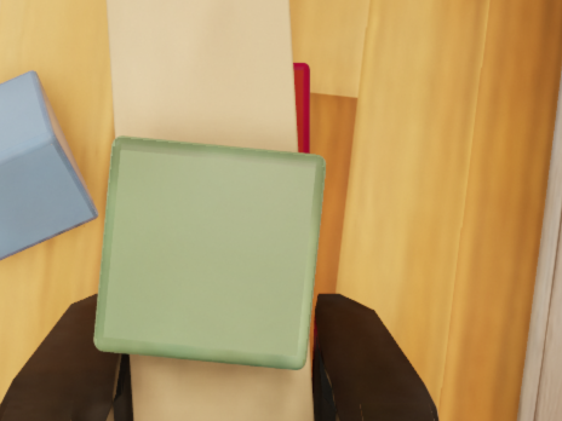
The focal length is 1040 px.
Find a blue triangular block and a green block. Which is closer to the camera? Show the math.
Blue triangular block: at (26, 184), depth: about 24.4 cm
Green block: at (199, 255), depth: about 13.8 cm
Comparison: 13.8 < 24.4
Answer: green block
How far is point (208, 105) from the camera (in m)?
0.166
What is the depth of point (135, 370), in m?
0.168
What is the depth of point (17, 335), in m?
0.259
